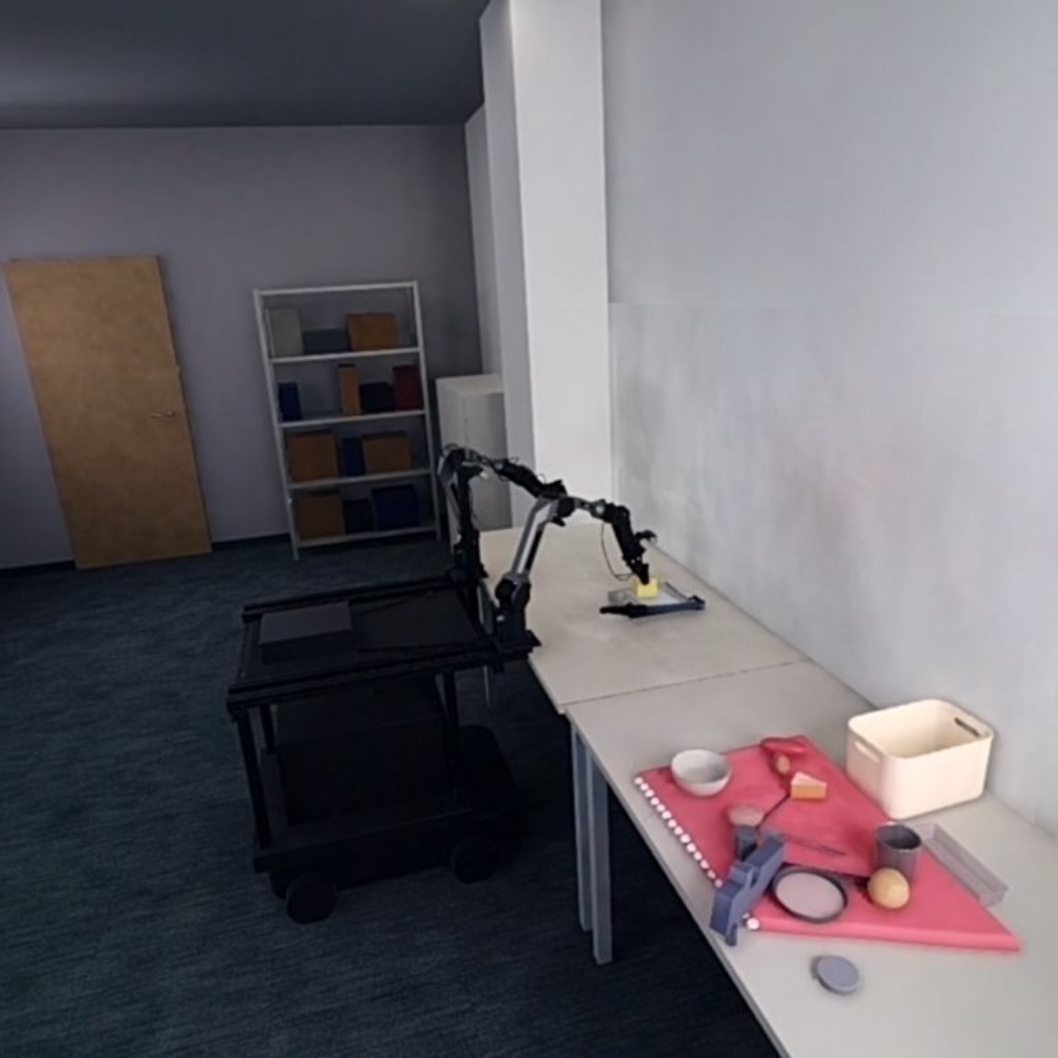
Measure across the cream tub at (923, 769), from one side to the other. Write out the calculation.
Actual size: about 21.0 cm
Edge pixels: (907, 703), (933, 809)
Size in pixels = sqrt((933 - 907)^2 + (809 - 703)^2) = 109 px
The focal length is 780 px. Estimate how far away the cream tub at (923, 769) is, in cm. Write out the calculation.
Distance from the camera = focal length * actual size / size in pixels = 780 * 21.0 / 109 = 150.3 cm
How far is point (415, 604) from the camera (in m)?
2.621
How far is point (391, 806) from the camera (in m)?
2.398
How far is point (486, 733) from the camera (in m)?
2.858
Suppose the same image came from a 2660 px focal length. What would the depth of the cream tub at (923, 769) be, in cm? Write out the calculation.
Distance from the camera = focal length * actual size / size in pixels = 2660 * 21.0 / 109 = 512.5 cm
